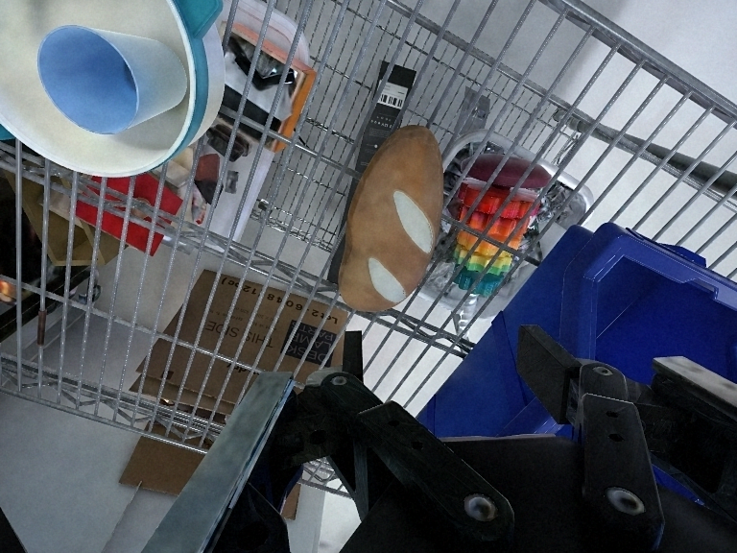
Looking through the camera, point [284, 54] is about 0.58 m away.
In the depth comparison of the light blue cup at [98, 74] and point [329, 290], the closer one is the light blue cup at [98, 74].
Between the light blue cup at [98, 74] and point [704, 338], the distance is 0.43 m.
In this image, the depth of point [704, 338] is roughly 0.27 m.
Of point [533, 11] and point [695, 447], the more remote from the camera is point [533, 11].
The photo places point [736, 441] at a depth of 0.09 m.
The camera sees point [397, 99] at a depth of 0.68 m.
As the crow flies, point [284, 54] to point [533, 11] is 0.57 m.
